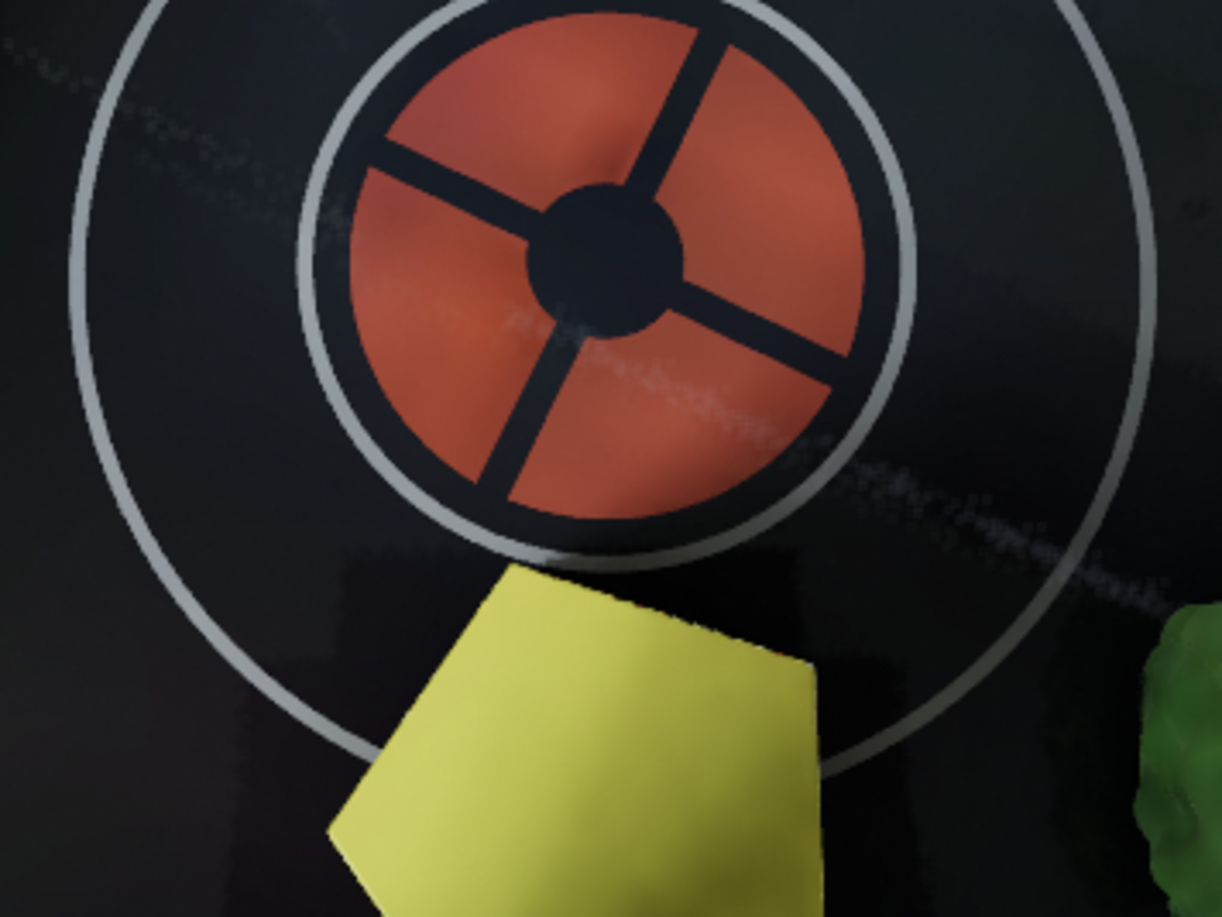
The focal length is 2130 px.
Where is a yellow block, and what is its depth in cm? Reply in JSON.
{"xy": [598, 812], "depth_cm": 16.2}
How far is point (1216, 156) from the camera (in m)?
0.210
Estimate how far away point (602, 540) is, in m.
0.206
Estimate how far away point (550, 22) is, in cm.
21.6
